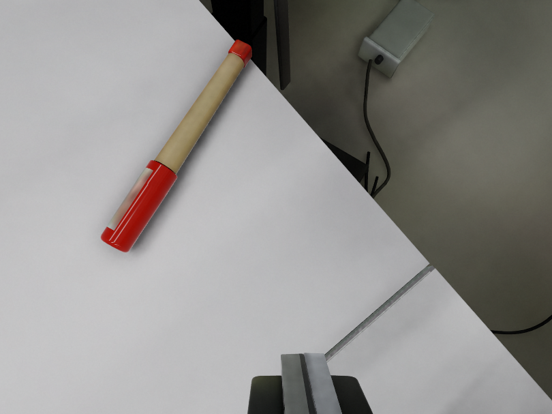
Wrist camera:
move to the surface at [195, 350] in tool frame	46 mm left / 25 mm down / 91 mm forward
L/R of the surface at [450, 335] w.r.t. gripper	right
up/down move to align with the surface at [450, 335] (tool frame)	19 mm down
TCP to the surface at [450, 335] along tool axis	97 mm
